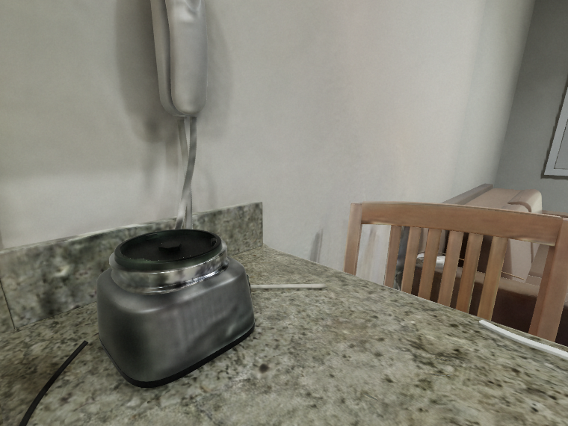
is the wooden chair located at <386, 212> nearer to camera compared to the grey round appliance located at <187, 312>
no

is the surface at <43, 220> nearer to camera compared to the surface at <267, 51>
yes

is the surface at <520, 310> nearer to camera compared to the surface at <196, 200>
no

